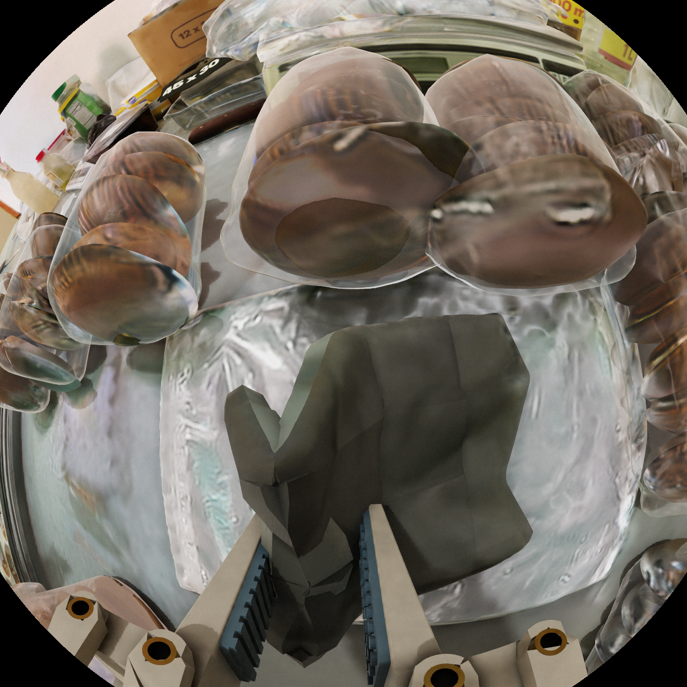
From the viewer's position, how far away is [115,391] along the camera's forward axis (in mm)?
183

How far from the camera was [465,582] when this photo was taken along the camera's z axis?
10.3 centimetres

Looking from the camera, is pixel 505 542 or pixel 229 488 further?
pixel 229 488

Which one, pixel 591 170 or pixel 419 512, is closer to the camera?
pixel 591 170

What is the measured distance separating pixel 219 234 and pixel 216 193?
58 mm

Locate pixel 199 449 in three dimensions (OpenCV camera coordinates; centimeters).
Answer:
(-8.6, 6.4, 14.8)

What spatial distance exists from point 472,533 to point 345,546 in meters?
0.069

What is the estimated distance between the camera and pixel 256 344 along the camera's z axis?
0.160 meters

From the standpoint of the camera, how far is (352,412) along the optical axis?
7.7 cm

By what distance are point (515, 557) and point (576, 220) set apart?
161 mm

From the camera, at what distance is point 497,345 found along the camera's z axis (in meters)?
0.109

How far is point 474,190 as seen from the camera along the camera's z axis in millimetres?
75

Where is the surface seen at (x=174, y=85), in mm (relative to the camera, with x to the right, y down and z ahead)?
(-228, -349, 221)

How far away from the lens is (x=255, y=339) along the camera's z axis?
0.161m

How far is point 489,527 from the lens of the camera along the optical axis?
0.093m

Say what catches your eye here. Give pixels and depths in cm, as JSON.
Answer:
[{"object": "bottle", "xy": [56, 198], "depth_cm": 38.3}, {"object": "dark grey cloth", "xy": [402, 410], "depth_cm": 9.6}]

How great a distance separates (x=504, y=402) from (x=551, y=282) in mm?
62

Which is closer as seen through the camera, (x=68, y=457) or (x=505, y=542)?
(x=505, y=542)
